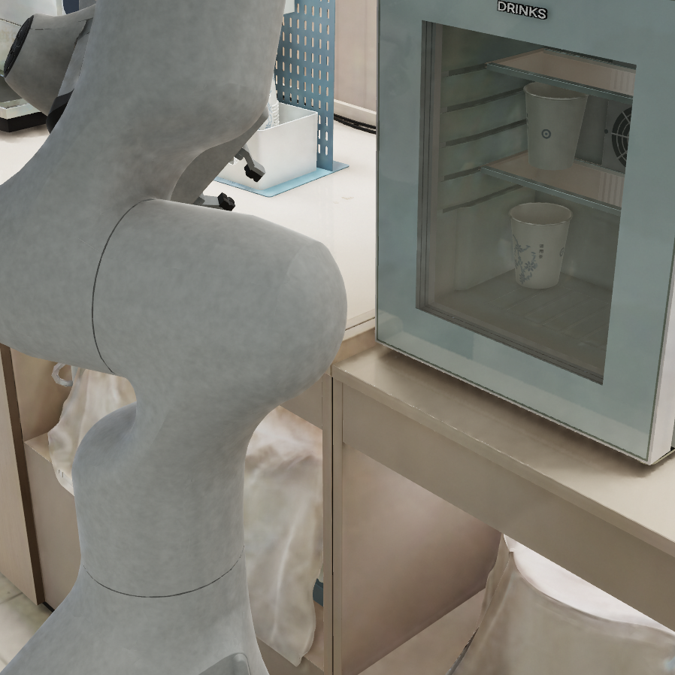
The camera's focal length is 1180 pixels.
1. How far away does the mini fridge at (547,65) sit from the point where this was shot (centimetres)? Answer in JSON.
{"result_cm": 108.0}
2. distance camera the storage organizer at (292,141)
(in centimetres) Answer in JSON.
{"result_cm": 187.2}
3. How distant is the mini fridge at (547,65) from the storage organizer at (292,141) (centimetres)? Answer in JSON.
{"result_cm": 83.7}
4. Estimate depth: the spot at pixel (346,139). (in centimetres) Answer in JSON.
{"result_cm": 210.2}
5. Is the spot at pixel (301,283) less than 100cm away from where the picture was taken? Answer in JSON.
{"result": true}
